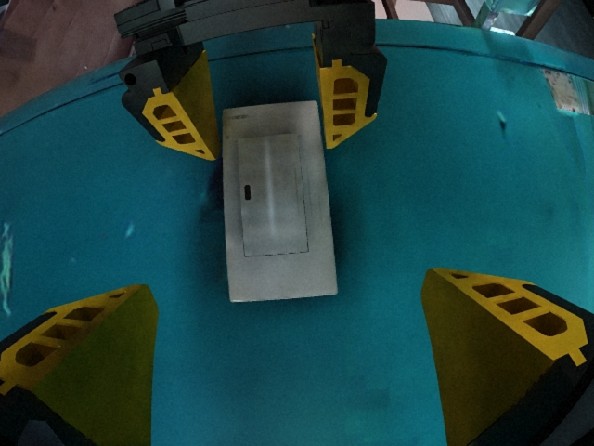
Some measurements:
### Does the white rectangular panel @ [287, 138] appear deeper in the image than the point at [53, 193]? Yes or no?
No

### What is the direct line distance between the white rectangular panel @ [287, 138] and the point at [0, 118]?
~444mm

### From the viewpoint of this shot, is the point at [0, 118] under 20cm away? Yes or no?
No

